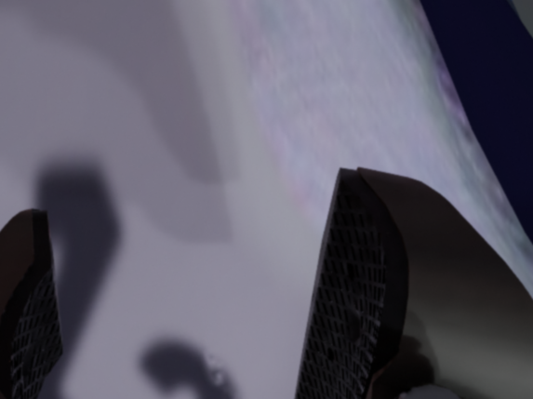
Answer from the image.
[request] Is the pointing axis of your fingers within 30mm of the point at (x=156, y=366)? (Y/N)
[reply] N.
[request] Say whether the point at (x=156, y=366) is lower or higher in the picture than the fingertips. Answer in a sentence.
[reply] In the picture, the point at (x=156, y=366) appears lower than the fingertips.
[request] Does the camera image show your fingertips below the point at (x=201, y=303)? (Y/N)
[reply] N.
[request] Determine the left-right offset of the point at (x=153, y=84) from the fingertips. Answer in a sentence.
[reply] For the fingers to line up with the point at (x=153, y=84), the hand should shift 8mm to the left.
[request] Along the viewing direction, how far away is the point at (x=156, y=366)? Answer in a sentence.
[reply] The distance from the camera to the point at (x=156, y=366) comes out to 178mm.
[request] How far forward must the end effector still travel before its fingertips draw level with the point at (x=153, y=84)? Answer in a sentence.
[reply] The approach depth from the fingertips to the point at (x=153, y=84) is about 51mm.
